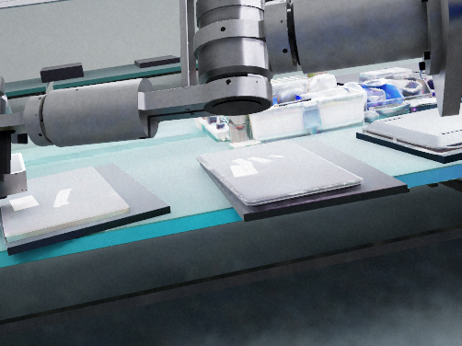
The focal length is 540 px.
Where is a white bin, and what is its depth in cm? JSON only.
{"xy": [282, 122], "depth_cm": 147.3}
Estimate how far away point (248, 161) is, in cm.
120.0
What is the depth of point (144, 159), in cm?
148.1
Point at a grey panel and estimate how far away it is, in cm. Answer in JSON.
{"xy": [61, 190], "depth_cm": 120.6}
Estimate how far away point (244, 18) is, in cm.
54.3
